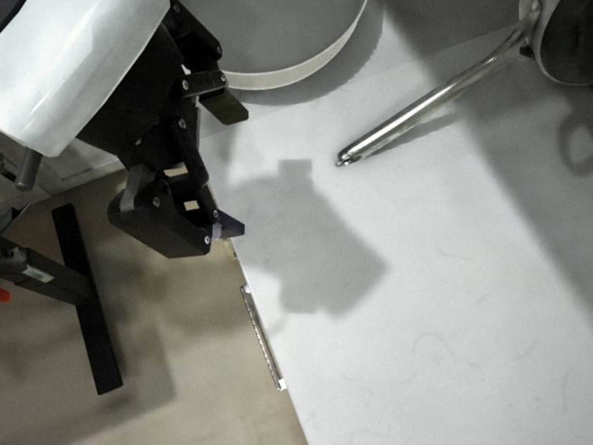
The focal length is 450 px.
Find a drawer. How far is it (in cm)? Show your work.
Location: (280, 381)
Edge pixels: (243, 285), (282, 389)
Size in the image = √((282 − 243)² + (389 − 285)²) = 111 px
True size ≈ 14.2 cm
Distance = focal length × true size ÷ size in the image = 450 × 14.2 ÷ 111 = 57.6 cm
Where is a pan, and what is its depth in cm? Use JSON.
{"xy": [580, 55], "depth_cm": 50.7}
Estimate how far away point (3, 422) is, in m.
1.327
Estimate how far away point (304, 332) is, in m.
0.438
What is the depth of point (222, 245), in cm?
146.4
